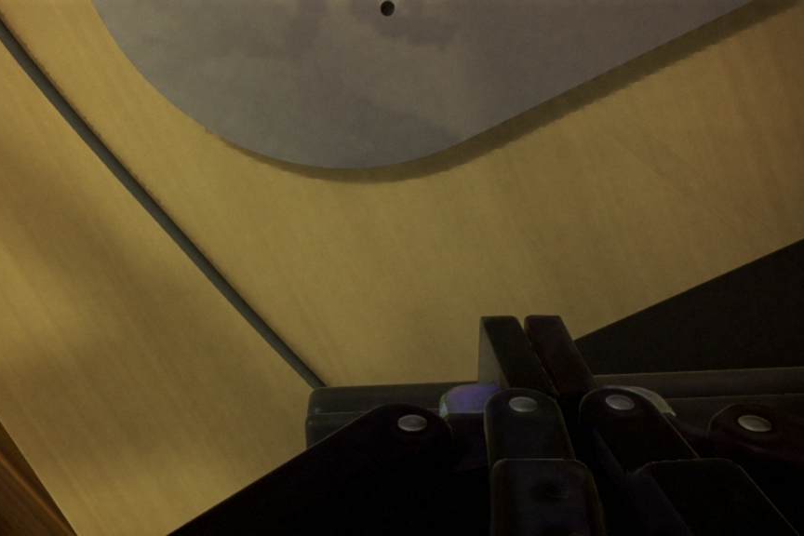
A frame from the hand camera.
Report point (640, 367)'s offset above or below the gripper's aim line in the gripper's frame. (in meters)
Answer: The TCP, moving up or down in the gripper frame to center on point (640, 367), needs to go 0.046 meters down.
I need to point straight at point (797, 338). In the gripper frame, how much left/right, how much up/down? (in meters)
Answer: Move the gripper 0.102 meters right and 0.026 meters down.
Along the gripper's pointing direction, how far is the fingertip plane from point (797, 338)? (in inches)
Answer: Roughly 2.9 inches ahead of the tips.
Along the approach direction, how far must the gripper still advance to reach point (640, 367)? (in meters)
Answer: Point (640, 367) is 0.093 meters ahead.
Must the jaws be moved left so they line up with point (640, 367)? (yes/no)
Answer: no
